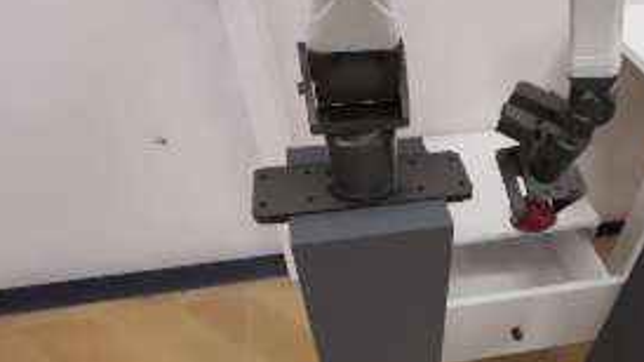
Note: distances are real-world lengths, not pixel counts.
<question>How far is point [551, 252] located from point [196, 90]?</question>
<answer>About 840 mm</answer>
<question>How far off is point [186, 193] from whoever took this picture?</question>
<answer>About 1284 mm</answer>
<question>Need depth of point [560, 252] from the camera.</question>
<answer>About 989 mm</answer>
